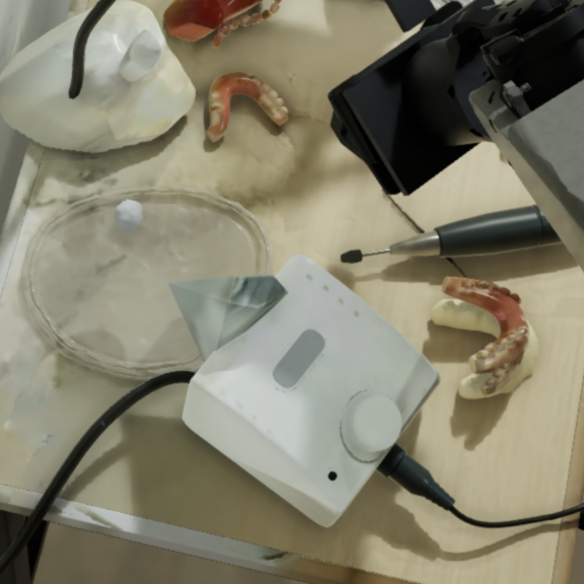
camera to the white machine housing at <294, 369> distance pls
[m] 0.972
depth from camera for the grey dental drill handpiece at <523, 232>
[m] 1.084
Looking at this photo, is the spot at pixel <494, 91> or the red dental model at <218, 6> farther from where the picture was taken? red dental model at <218, 6>
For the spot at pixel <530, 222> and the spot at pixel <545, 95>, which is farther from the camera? spot at pixel <530, 222>
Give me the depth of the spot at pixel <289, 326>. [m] 0.980
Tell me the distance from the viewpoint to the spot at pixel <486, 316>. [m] 1.067
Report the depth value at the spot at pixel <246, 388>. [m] 0.964
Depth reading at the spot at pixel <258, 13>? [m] 1.126
